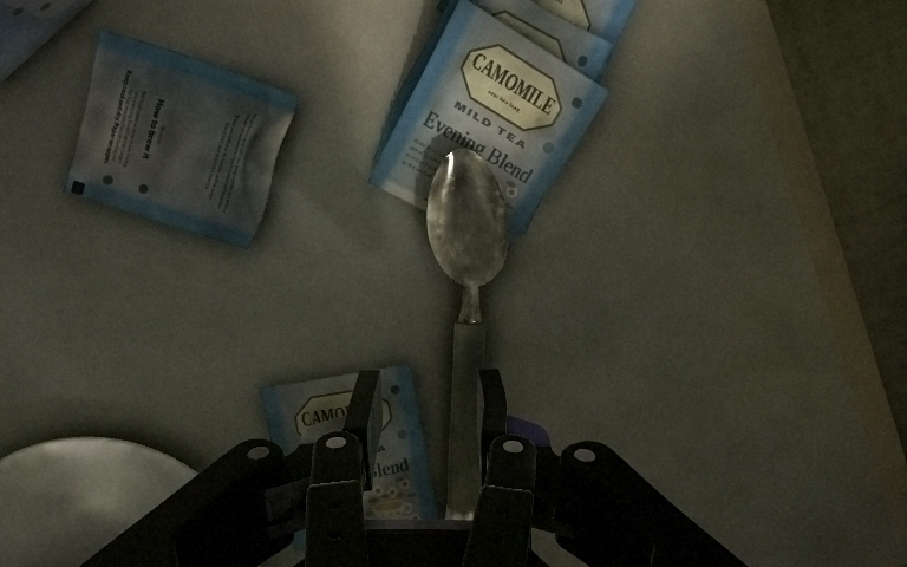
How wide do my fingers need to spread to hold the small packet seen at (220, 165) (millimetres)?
~79 millimeters
